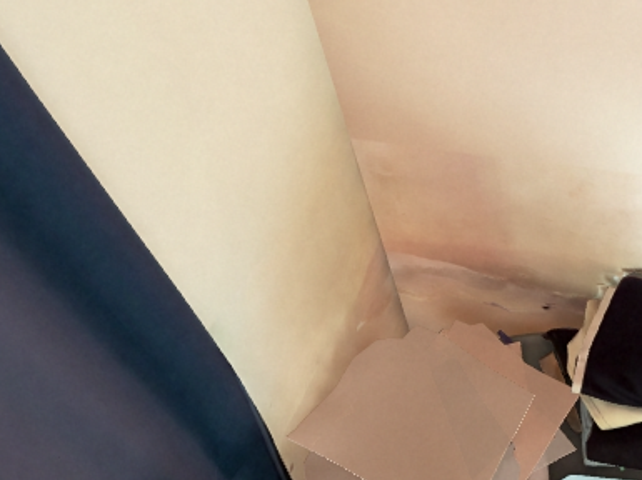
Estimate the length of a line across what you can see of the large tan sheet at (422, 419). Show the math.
Real span ≈ 32.1 cm
Edges: (343, 374), (498, 463)
Span in the image = √((498 − 343)² + (463 − 374)²) = 179 px
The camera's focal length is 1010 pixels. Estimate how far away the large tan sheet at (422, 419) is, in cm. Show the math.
Depth = focal length × real span / span in the image = 1010 × 32.1 / 179 = 181.1 cm
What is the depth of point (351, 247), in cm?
184.3
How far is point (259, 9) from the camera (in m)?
1.324
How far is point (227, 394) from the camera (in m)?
1.361
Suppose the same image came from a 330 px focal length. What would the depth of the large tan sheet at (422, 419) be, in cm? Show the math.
Depth = focal length × real span / span in the image = 330 × 32.1 / 179 = 59.2 cm
